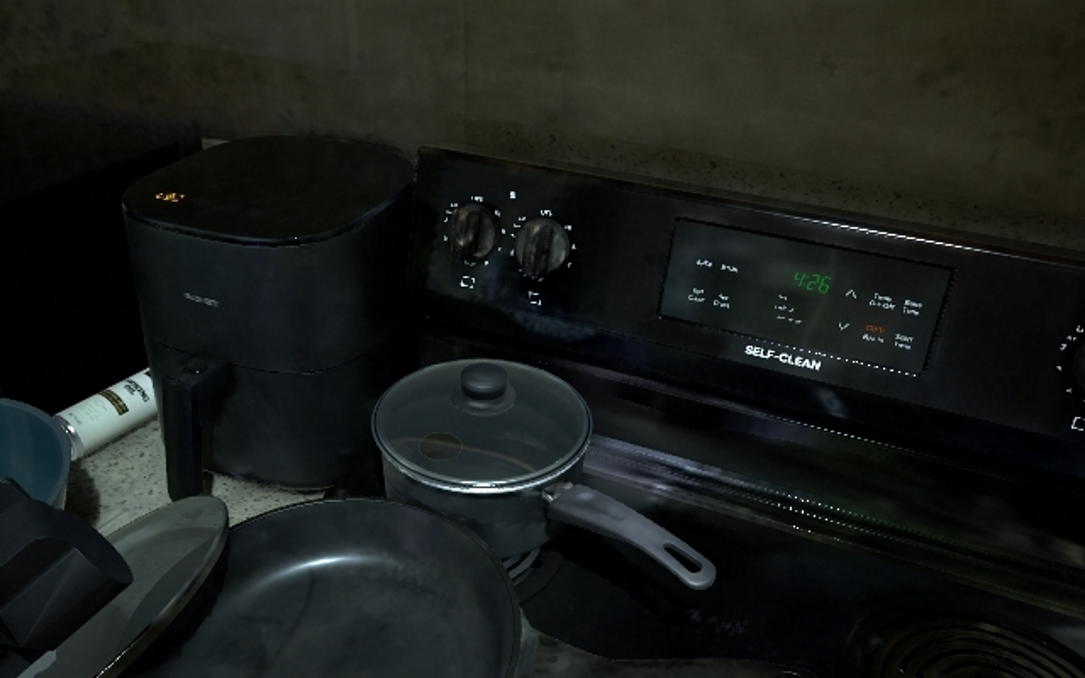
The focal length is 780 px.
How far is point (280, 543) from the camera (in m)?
0.64
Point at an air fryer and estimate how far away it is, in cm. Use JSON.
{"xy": [333, 436], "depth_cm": 78.4}
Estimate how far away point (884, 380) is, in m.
0.66
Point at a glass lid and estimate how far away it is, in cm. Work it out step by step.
Position in the image: (472, 448)
Edges: (371, 424), (592, 424)
Span in the image = 592 - 371 = 221 px
True span ≈ 19.4 cm
Depth = focal length * true span / span in the image = 780 * 19.4 / 221 = 68.5 cm
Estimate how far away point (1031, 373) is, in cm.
62.2
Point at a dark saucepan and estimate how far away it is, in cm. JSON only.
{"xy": [512, 529], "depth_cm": 65.4}
